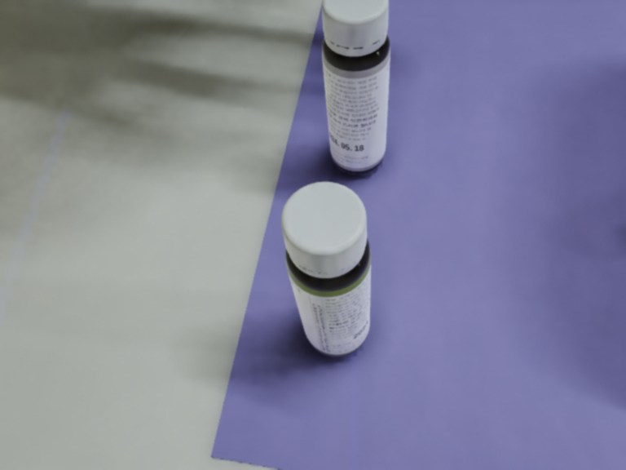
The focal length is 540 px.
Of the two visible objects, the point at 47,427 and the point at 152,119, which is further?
the point at 152,119

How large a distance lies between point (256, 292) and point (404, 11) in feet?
0.561

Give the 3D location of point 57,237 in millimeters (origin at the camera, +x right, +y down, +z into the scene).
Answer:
(-110, 1, 232)

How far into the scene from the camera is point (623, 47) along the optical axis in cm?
25.6

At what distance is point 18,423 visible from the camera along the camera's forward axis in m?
0.194

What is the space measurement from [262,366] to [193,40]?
0.182 meters

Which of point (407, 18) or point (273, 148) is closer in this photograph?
point (273, 148)

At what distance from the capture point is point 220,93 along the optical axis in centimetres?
26.6

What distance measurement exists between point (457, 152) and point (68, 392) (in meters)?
0.182

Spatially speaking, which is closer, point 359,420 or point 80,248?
point 359,420

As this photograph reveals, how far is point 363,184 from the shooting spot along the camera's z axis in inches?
9.09

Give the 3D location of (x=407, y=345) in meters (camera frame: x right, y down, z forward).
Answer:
(0.034, 0.040, 0.194)

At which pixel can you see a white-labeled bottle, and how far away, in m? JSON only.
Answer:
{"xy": [361, 83], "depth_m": 0.184}

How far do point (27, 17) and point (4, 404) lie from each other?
0.223m

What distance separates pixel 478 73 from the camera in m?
0.256

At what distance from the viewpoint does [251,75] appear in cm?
27.0

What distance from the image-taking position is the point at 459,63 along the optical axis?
0.261 metres

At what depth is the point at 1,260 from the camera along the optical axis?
0.229 metres
